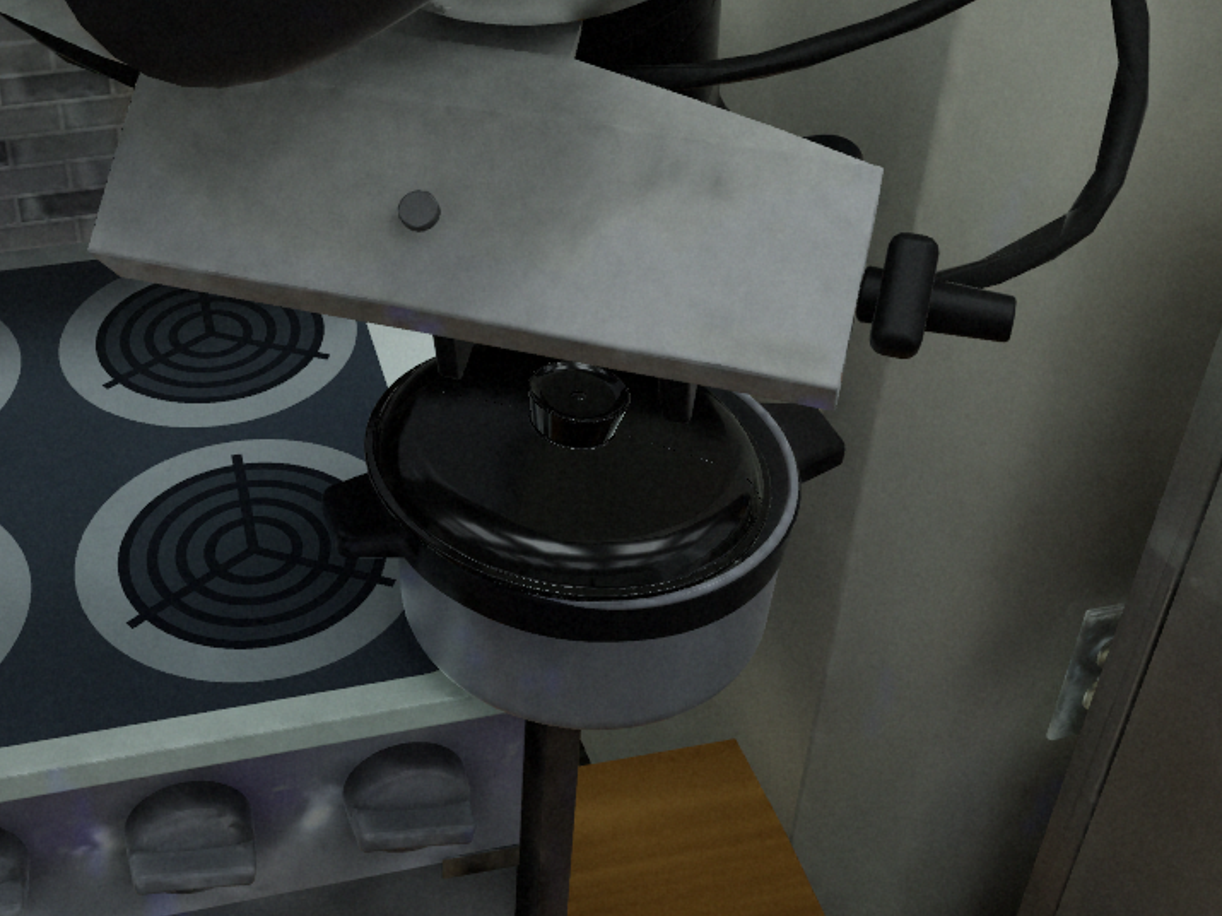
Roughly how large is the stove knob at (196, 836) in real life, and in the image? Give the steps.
Actual size ~ 4.1 cm
Edge pixels: (125, 842), (254, 832)
Size in the image = sqrt((254 - 125)**2 + (842 - 832)**2) = 129 px
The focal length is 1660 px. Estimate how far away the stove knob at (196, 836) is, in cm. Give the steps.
Depth = focal length * actual size / size in the image = 1660 * 4.1 / 129 = 52.8 cm
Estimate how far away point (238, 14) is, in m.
0.192
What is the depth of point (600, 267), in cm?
27.6
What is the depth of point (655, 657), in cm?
47.4
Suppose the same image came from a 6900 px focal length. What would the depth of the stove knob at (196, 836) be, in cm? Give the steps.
Depth = focal length * actual size / size in the image = 6900 * 4.1 / 129 = 219.3 cm
